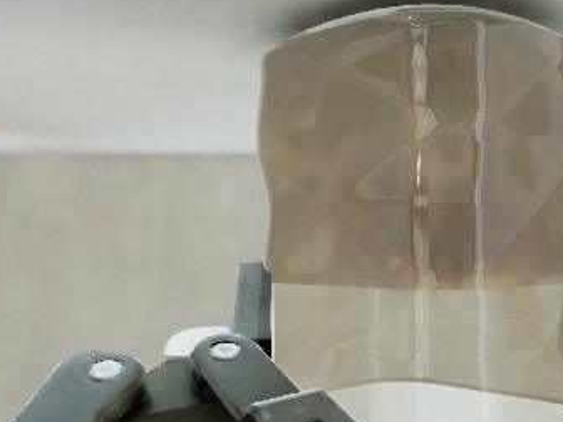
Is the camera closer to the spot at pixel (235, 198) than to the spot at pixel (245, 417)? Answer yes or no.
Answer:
no
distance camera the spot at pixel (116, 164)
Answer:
0.379 m
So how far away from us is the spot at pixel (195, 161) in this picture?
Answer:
0.379 m
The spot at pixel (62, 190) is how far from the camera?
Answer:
0.378 m
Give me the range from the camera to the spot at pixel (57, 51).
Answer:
0.181 m
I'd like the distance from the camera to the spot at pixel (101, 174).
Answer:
0.379 m
